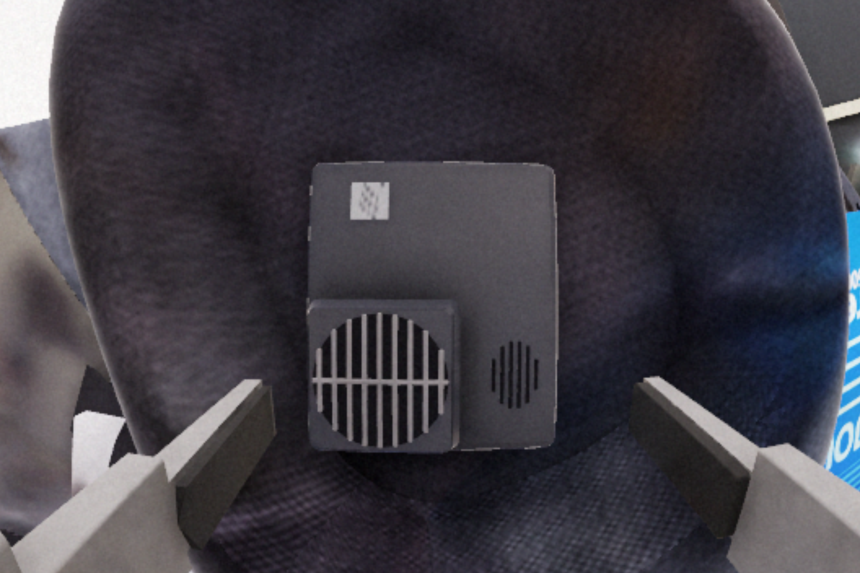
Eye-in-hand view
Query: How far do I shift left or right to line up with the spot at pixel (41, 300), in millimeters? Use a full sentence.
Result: Lining my fingers up with the spot at pixel (41, 300) takes a sideways move of 167 mm to the left.
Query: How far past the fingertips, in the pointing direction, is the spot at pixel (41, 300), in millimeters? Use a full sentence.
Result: The forward distance from the fingertips along the gripper's axis to the spot at pixel (41, 300) is 60 mm.
